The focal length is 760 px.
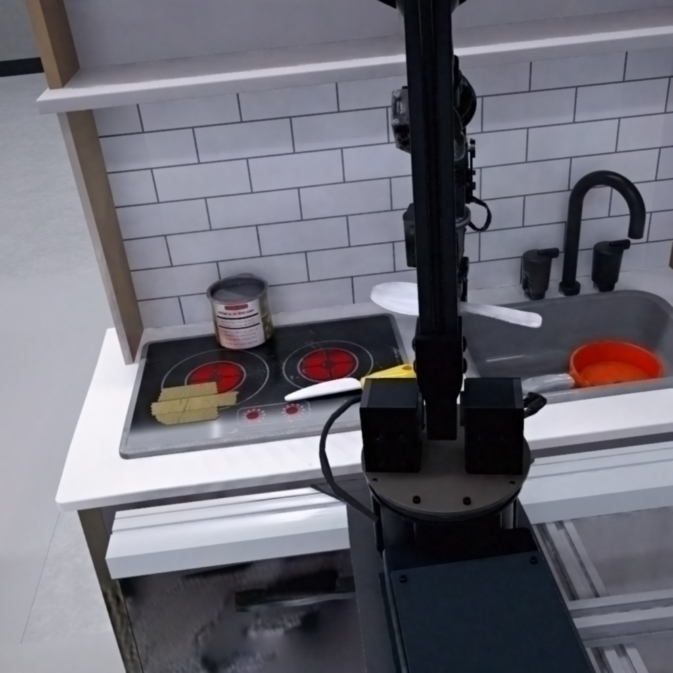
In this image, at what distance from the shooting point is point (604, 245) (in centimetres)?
83.3

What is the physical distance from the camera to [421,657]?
1.245 feet

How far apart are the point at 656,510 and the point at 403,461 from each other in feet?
1.271

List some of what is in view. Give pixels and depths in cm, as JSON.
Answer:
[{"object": "tap spout", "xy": [576, 194], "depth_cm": 79.3}, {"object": "tap knob", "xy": [601, 269], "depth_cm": 83.4}, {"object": "toy food can", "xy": [254, 327], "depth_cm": 78.9}]

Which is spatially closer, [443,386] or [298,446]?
[443,386]

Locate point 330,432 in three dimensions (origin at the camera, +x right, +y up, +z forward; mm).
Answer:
(-6, -86, 677)

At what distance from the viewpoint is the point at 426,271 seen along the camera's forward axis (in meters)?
0.387

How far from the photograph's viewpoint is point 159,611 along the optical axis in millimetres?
718

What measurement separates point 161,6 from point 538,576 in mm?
586

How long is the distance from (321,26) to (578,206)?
0.322 m

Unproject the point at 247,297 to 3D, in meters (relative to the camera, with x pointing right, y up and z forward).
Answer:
(-0.093, 0.041, 0.795)

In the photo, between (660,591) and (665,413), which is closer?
(660,591)

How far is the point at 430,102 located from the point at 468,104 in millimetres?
189

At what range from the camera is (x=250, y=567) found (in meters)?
0.699

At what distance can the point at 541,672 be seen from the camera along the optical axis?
14.41 inches

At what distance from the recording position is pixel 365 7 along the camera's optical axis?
715 millimetres

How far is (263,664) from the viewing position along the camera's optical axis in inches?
30.51

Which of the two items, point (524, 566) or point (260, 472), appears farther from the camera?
point (260, 472)
